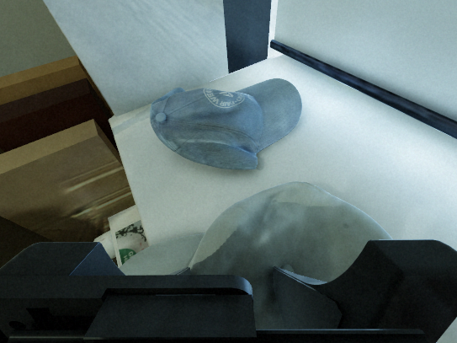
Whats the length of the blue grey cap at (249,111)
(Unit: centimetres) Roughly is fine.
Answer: 22
